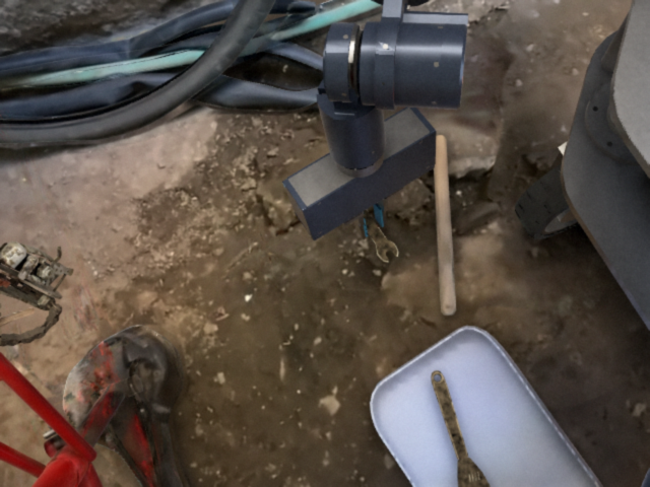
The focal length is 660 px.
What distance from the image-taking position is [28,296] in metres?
0.58

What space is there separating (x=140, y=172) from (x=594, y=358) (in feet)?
2.18

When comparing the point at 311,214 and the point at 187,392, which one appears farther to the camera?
the point at 187,392

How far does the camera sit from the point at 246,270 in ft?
2.94

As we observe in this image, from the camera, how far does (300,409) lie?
0.83 metres

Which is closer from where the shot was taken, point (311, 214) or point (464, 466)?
point (311, 214)

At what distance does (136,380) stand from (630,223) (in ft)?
1.80

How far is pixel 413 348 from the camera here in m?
0.85

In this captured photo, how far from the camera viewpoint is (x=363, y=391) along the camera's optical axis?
834 mm

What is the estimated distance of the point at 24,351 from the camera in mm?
883

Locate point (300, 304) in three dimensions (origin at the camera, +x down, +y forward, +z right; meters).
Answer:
(0.081, 0.875, -0.033)

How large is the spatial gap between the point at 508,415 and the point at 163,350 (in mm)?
429

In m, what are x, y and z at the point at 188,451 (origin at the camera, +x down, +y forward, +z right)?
(0.261, 0.827, -0.171)

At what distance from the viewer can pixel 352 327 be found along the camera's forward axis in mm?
860

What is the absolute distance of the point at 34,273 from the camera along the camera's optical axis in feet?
1.86

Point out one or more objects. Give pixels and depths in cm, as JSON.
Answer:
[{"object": "flat spanner", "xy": [377, 238], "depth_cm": 81.9}, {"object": "adjustable wrench", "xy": [469, 475], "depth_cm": 76.6}, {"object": "dark grey tyre", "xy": [46, 129], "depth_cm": 92.0}]

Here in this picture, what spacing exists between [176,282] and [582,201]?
53.1 centimetres

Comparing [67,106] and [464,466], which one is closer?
[464,466]
